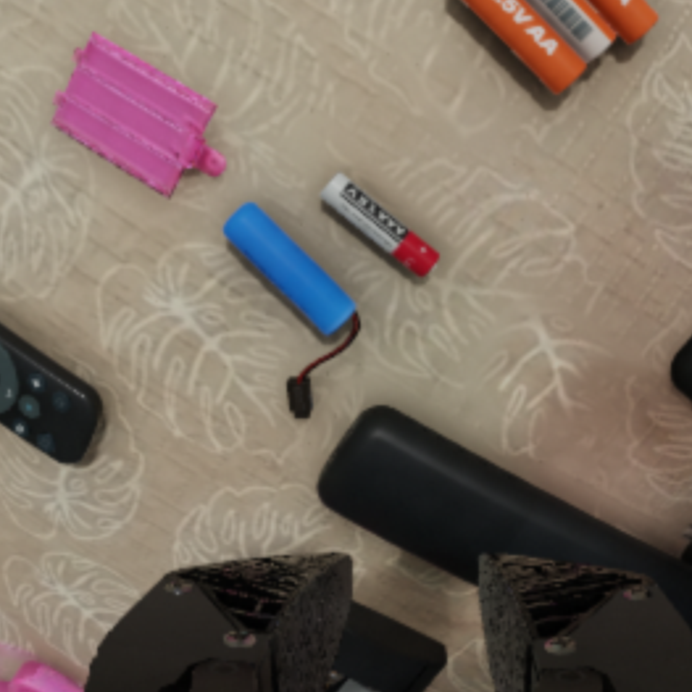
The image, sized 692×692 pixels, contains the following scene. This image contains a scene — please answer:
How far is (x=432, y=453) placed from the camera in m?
0.250

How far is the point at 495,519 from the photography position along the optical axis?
251 millimetres

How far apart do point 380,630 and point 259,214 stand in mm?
134

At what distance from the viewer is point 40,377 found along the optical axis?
26.1 cm

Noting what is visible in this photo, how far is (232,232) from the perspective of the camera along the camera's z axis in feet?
0.759

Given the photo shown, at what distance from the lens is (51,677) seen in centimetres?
33.7

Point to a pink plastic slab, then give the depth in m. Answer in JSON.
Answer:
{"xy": [161, 117], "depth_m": 0.233}

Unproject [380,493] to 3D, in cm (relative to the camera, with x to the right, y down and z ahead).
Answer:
(1.1, 5.2, 25.3)

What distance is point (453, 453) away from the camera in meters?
0.252

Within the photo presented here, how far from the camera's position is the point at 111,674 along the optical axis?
3.39 inches

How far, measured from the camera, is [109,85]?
0.231 m

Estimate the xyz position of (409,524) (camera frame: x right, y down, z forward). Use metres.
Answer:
(0.021, 0.064, 0.256)
